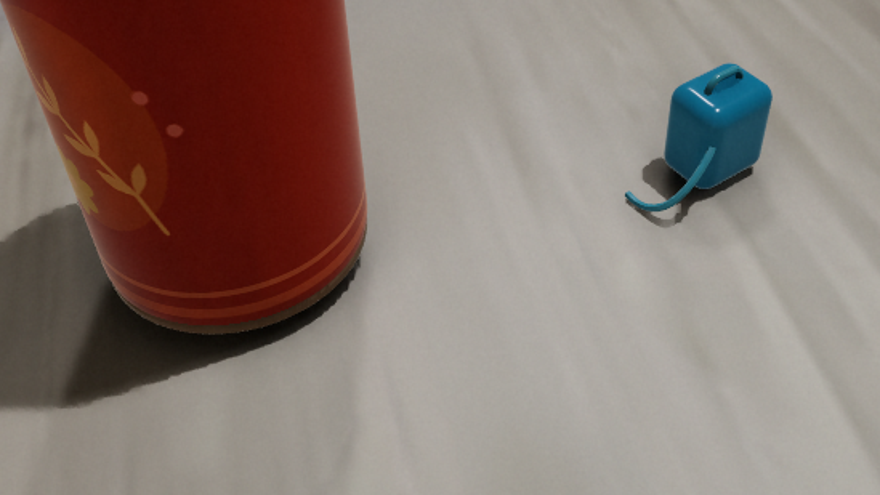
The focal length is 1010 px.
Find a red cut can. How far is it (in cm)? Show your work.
Location: (236, 140)
Edge pixels: (40, 103), (352, 68)
Size in pixels = sqrt((352 - 40)^2 + (103 - 68)^2) = 314 px
Real size ≈ 5.4 cm
Distance from the camera = focal length * real size / size in pixels = 1010 * 5.4 / 314 = 17.4 cm
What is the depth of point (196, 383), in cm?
20.1
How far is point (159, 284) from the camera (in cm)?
19.4
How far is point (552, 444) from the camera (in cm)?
18.9
